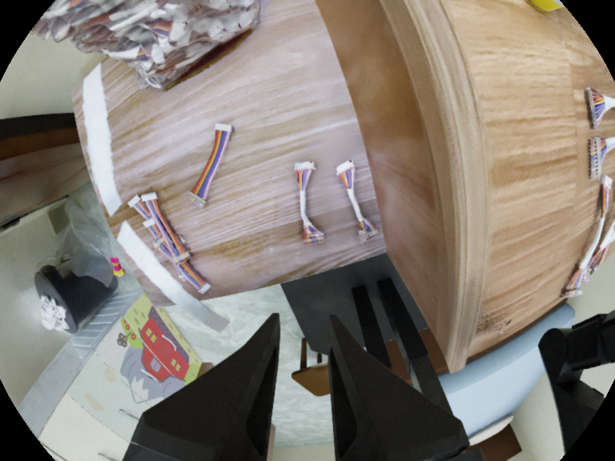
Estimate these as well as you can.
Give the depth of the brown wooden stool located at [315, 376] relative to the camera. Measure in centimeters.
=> 96.7 centimeters
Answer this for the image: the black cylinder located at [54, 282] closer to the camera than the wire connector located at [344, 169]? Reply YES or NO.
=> NO
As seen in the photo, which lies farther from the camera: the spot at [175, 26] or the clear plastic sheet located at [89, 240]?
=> the clear plastic sheet located at [89, 240]
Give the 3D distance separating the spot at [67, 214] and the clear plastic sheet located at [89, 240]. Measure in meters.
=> 0.311 meters
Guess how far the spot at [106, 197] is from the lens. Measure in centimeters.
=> 27.6 centimeters
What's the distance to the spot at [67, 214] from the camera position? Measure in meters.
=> 0.954 meters
